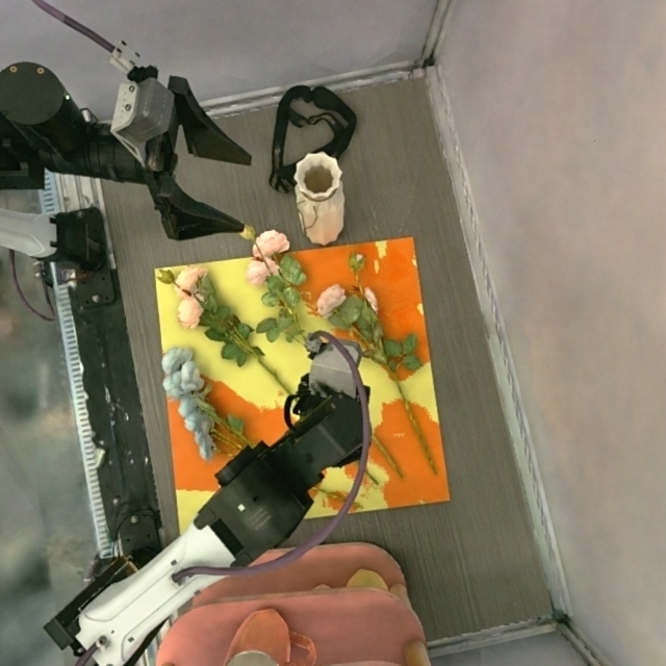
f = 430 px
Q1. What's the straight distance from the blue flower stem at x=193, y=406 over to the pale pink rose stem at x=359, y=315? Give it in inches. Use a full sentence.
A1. From the blue flower stem at x=193, y=406 to the pale pink rose stem at x=359, y=315 it is 14.2 inches.

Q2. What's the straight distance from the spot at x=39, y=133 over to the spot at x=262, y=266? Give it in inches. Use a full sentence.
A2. From the spot at x=39, y=133 to the spot at x=262, y=266 it is 18.0 inches.

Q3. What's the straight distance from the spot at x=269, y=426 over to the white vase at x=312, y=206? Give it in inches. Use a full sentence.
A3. From the spot at x=269, y=426 to the white vase at x=312, y=206 it is 16.9 inches.

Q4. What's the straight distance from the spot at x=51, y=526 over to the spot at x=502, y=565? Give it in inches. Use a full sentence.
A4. From the spot at x=51, y=526 to the spot at x=502, y=565 it is 34.5 inches.

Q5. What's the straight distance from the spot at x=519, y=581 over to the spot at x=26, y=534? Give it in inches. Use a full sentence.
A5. From the spot at x=519, y=581 to the spot at x=26, y=534 it is 37.7 inches.

